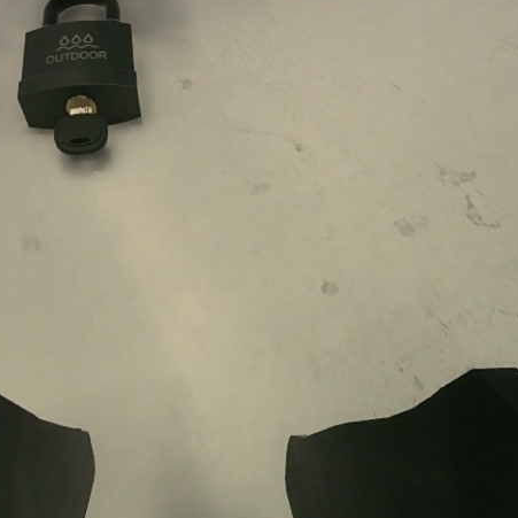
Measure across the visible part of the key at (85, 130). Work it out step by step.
Real size ≈ 2.5 cm
Endpoints: (53, 130), (107, 130)
Apparent size = 107 − 53 = 54 px
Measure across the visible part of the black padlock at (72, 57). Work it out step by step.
Real size ≈ 5.5 cm
Endpoints: (22, 63), (135, 51)
Apparent size = √((135 − 22)² + (63 − 51)²) = 114 px
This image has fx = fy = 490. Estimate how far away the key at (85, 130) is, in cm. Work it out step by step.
Distance = focal length × real size ÷ apparent size = 490 × 2.5 ÷ 54 = 22.7 cm
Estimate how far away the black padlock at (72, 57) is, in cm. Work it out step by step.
Distance = focal length × real size ÷ apparent size = 490 × 5.5 ÷ 114 = 23.6 cm
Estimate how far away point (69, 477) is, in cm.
9.0
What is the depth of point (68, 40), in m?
0.24
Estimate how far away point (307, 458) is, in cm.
9.0
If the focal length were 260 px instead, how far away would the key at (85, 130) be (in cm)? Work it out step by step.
Distance = focal length × real size ÷ apparent size = 260 × 2.5 ÷ 54 = 12.0 cm
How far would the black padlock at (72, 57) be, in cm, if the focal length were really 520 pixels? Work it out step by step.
Distance = focal length × real size ÷ apparent size = 520 × 5.5 ÷ 114 = 25.1 cm
